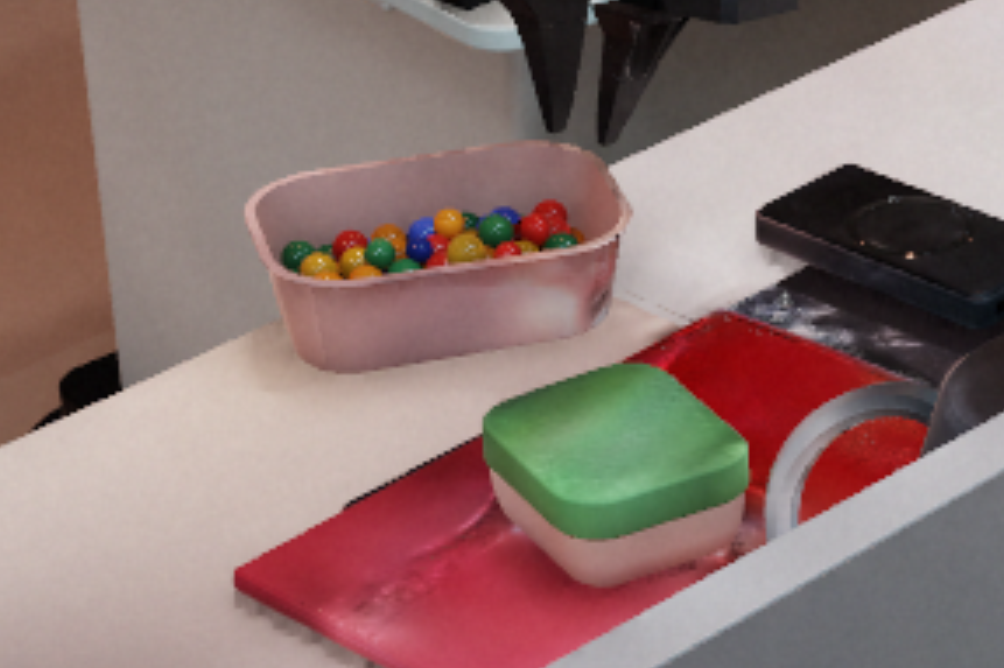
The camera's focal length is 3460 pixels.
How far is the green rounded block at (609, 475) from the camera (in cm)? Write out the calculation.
Real size ≈ 10.1 cm
Edge pixels: (504, 511), (737, 433)
Apparent size = sqrt((737 - 504)^2 + (511 - 433)^2) = 246 px
Distance = focal length * real size / apparent size = 3460 * 10.1 / 246 = 142.1 cm
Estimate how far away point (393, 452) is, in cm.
150.7
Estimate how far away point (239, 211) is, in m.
2.475
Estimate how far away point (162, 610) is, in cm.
141.3
